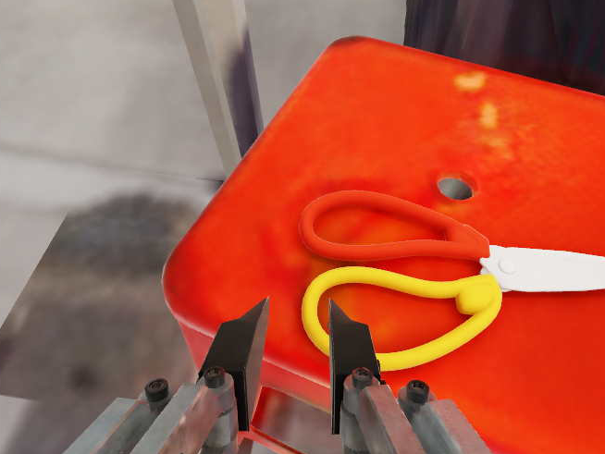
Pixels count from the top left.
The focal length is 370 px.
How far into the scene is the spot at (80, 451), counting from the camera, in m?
0.064 m
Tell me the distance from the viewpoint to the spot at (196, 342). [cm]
22.6 cm
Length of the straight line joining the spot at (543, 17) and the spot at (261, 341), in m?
0.310 m
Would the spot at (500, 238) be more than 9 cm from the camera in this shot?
yes
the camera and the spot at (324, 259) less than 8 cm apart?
no
